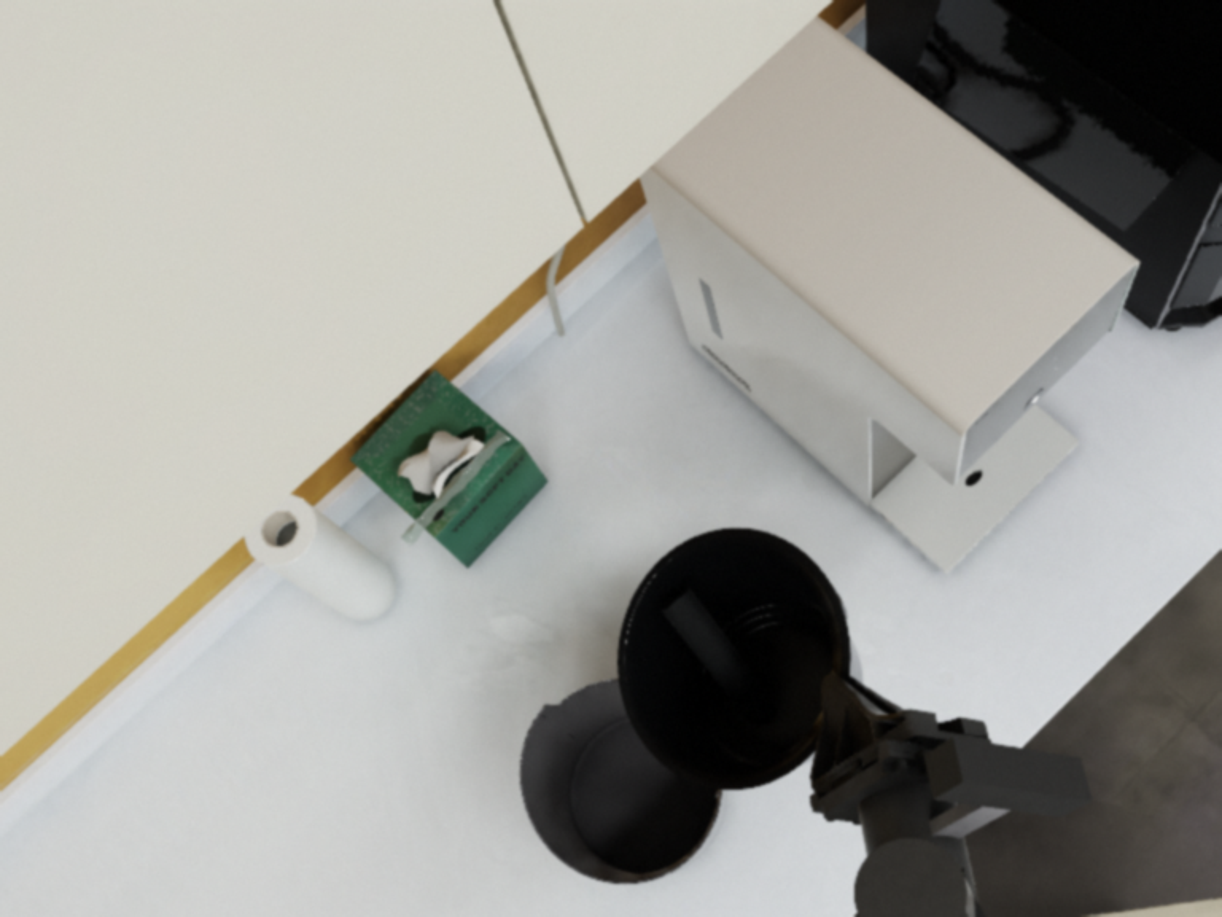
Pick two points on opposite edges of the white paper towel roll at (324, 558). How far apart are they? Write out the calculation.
Real span ≈ 6.2 cm
Opposite edges: (302, 588), (346, 532)
Span in the image = √((346 − 302)² + (588 − 532)²) = 71 px
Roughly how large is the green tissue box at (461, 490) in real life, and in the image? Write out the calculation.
Real span ≈ 15.7 cm
Opposite edges: (386, 421), (504, 530)
Span in the image = √((504 − 386)² + (530 − 421)²) = 161 px
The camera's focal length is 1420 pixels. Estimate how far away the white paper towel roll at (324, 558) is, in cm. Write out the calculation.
Depth = focal length × real span ÷ span in the image = 1420 × 6.2 ÷ 71 = 124.0 cm
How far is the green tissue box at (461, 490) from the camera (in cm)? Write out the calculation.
Depth = focal length × real span ÷ span in the image = 1420 × 15.7 ÷ 161 = 138.5 cm
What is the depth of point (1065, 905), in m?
1.969
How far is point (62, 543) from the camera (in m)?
0.568
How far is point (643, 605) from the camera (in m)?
1.012
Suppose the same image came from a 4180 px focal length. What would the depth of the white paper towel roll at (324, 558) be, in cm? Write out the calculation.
Depth = focal length × real span ÷ span in the image = 4180 × 6.2 ÷ 71 = 365.0 cm
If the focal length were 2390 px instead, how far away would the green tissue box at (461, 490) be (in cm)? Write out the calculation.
Depth = focal length × real span ÷ span in the image = 2390 × 15.7 ÷ 161 = 233.1 cm
